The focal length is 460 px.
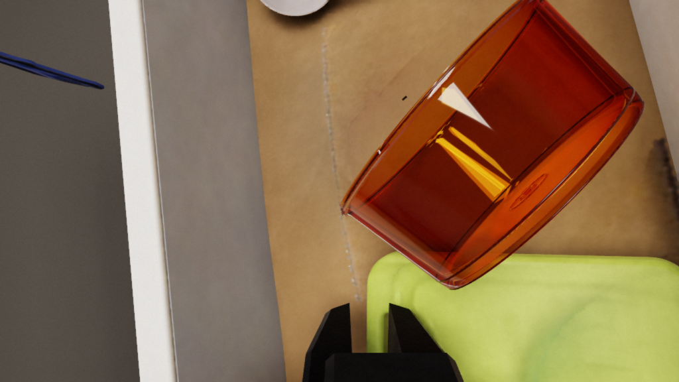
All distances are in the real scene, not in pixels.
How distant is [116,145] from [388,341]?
1.171m

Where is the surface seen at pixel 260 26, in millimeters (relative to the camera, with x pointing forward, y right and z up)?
(216, -37, 77)

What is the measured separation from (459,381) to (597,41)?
0.145 metres

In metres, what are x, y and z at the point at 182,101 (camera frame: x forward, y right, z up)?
(0.166, -0.056, 0.032)

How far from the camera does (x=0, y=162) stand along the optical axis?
136.0 cm

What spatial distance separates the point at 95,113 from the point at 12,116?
34.5cm

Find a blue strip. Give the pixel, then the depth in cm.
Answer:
[52,73], 21.8 cm

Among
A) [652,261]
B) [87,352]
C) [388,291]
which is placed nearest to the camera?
[652,261]

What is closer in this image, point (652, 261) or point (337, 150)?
point (652, 261)

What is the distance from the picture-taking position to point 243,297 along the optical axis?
178mm

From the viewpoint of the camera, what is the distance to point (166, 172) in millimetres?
152

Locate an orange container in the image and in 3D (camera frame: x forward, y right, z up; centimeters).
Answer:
(438, 207), at (10.8, 2.3, -0.4)

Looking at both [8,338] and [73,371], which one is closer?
[73,371]

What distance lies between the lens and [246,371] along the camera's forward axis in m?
0.172

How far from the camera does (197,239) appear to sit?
16.0 centimetres

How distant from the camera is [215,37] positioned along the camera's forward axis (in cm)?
19.2

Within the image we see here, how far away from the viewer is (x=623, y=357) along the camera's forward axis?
14.8 centimetres

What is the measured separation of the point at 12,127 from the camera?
1348mm
